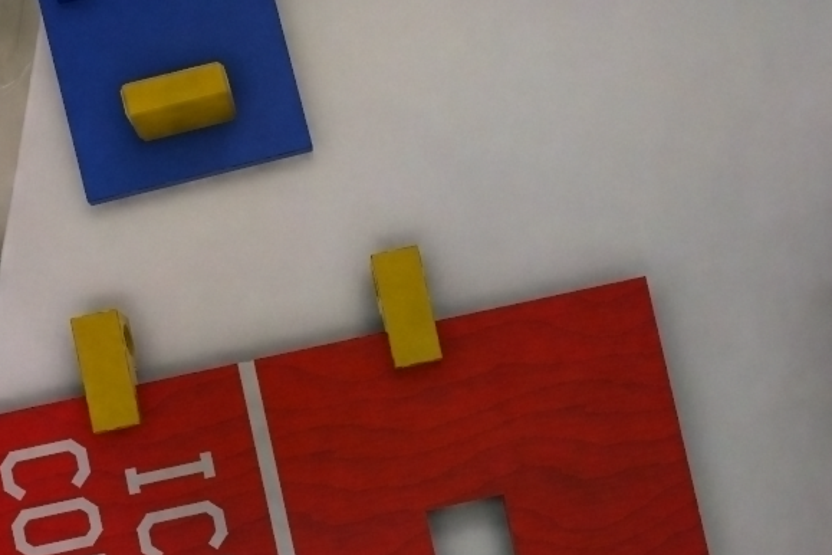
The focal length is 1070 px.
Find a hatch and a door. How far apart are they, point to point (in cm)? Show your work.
Hatch: at (144, 58), depth ≈ 27.9 cm
Door: at (285, 472), depth ≈ 26.6 cm
Offset in the image plane ≈ 11.4 cm
Depth offset = 27.9 − 26.6 = 1.3 cm
Straight-line distance = √(offset in the image plane² + depth offset²) = √(11.4² + 1.3²) = 11.5 cm
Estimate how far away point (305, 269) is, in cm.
28.0
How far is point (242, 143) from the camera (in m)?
0.278
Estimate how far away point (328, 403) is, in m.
0.267
